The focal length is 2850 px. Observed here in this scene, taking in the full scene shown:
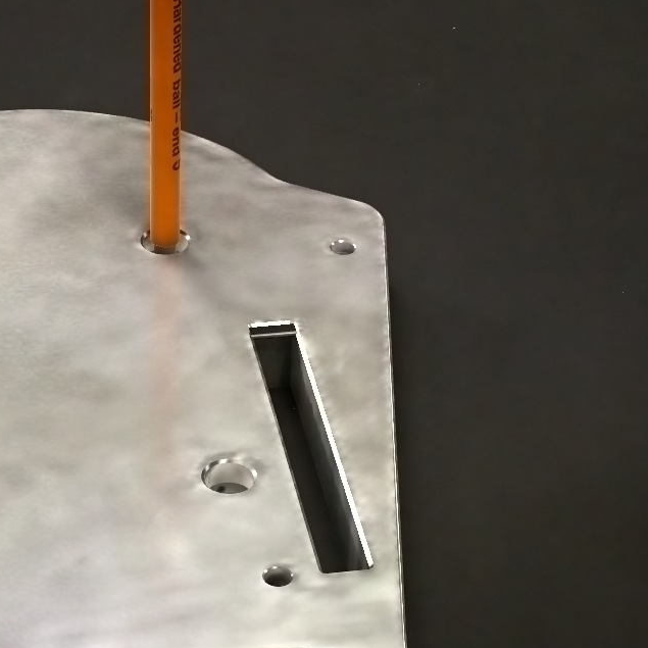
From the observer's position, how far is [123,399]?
69.2 cm

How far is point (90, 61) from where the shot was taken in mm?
862

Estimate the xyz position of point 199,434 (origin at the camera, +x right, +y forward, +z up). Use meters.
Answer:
(-0.030, 0.682, -0.026)

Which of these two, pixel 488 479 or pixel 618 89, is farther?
pixel 618 89

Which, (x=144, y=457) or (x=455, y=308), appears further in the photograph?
(x=455, y=308)

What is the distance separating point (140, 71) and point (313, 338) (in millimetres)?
172

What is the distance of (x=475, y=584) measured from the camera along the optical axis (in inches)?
26.45

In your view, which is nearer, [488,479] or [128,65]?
[488,479]

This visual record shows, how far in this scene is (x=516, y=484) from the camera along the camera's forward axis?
70.3 cm

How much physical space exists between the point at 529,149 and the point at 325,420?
17.0 centimetres

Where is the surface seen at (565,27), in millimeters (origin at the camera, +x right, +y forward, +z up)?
(75, 889, 93)

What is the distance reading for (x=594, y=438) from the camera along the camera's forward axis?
2.359 feet

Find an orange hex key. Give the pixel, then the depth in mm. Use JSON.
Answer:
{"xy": [161, 70], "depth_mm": 714}

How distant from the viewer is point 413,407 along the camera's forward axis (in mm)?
727

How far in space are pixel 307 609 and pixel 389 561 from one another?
25mm

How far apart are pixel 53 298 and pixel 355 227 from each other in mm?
85

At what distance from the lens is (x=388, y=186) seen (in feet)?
2.661

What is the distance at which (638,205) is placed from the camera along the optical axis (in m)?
0.807
